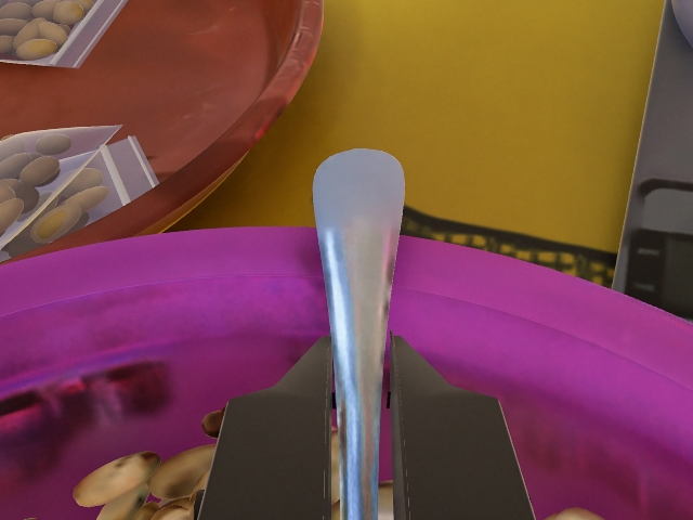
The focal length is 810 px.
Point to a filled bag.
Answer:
(31, 152)

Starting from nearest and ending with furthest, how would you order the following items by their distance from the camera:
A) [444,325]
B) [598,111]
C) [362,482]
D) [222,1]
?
1. [362,482]
2. [444,325]
3. [598,111]
4. [222,1]

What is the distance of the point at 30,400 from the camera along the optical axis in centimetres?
14.7

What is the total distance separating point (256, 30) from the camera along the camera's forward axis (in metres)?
0.324

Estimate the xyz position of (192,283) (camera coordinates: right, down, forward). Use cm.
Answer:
(-2.7, 0.4, 14.4)

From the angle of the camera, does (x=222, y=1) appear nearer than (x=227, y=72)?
No

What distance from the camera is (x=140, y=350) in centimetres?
15.0

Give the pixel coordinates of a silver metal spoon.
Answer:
(358, 303)

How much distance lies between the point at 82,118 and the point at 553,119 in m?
0.168

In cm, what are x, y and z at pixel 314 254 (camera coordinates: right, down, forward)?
(-0.6, -0.1, 14.5)

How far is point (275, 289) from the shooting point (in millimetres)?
145

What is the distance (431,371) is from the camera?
11.3cm

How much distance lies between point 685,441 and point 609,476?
0.050 ft

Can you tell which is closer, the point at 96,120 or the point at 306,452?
the point at 306,452

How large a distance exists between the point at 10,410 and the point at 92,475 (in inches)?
0.75

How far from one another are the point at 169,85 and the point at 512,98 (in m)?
0.127

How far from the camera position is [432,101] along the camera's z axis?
0.944ft

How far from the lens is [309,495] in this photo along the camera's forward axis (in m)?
0.081

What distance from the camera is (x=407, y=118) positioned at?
0.283 m
